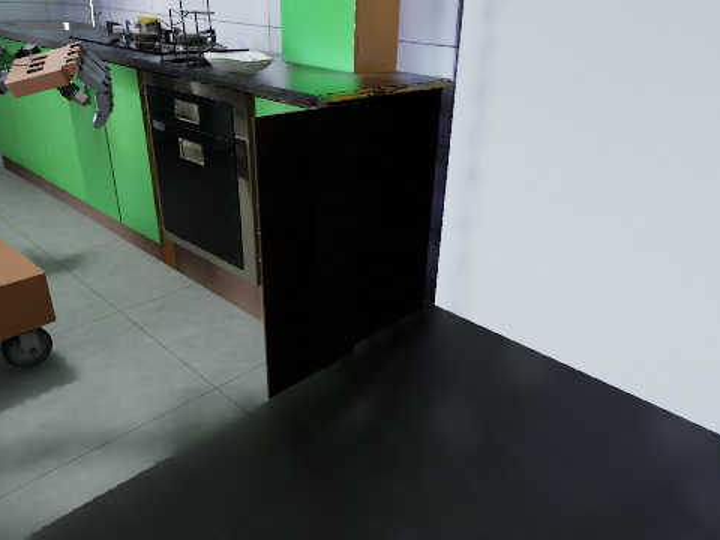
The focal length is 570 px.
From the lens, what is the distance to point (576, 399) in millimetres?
1640

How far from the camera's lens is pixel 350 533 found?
1222mm

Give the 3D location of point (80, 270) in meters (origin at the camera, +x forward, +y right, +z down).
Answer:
(2.304, -1.114, 0.003)

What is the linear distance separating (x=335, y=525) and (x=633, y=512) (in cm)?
68.5

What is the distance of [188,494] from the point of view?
131.0 centimetres

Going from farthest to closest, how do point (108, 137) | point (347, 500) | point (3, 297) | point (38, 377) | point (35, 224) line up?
1. point (35, 224)
2. point (108, 137)
3. point (38, 377)
4. point (3, 297)
5. point (347, 500)

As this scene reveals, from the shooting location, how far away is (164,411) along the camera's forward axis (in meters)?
1.561

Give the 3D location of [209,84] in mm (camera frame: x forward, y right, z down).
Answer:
(1727, -453, -559)

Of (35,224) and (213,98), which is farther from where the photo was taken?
(35,224)

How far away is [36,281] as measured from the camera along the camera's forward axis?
158.5 centimetres

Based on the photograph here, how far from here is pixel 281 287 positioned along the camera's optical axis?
1.504 metres

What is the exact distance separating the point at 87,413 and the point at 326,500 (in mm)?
714

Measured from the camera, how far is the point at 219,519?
1249mm

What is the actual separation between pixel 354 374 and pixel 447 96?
912 mm

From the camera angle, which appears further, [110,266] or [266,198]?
[110,266]

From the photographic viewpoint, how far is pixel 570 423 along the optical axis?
1.547m

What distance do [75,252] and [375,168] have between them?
1499mm
